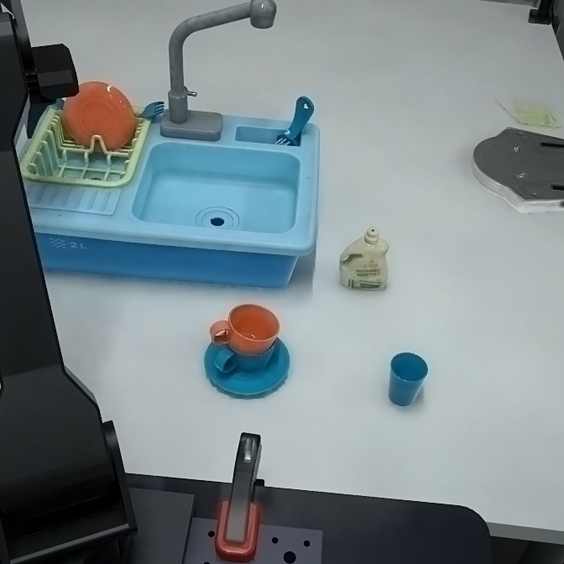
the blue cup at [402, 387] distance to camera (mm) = 827
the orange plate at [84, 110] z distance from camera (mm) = 1025
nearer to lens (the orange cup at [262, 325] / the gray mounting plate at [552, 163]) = orange cup
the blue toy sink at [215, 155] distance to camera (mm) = 1034
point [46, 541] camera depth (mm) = 479
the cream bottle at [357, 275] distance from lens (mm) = 961
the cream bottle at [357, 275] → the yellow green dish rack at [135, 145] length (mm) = 337
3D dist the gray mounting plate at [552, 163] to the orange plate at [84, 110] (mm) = 703
